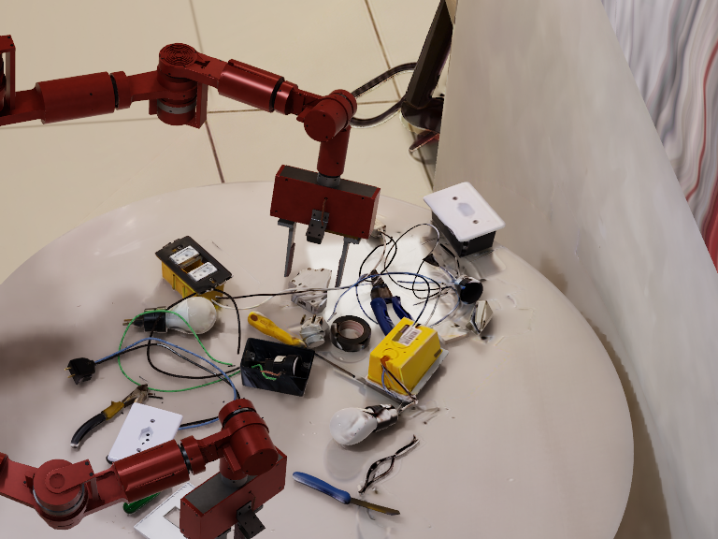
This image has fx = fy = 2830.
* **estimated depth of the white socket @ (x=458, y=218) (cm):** 462
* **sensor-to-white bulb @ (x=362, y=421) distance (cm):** 429
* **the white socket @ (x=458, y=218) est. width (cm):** 9
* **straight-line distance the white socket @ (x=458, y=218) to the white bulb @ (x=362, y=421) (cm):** 48
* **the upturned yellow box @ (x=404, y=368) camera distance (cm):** 436
